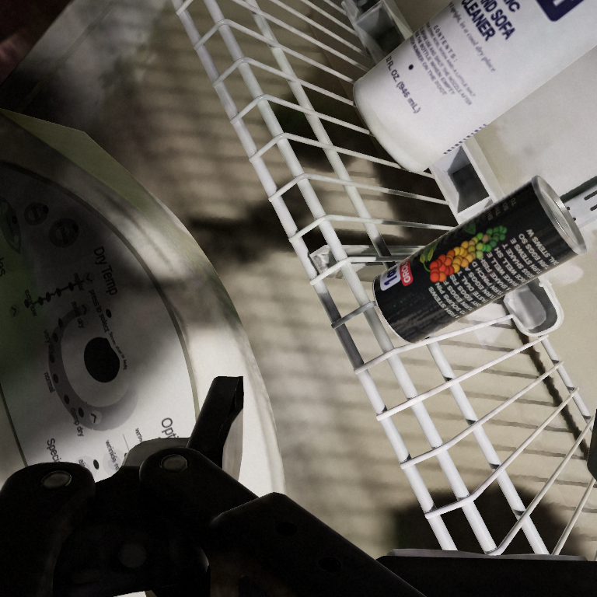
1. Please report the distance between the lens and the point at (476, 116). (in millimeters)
431 mm.
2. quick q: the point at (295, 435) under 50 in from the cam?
Yes
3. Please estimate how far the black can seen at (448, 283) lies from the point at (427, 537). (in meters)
About 0.446 m, straight-line.
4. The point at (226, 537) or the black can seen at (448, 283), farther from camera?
The black can seen at (448, 283), I'd say.
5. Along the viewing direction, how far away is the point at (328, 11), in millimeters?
It's about 685 mm away.
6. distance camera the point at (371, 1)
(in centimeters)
It's about 61.0 cm away.
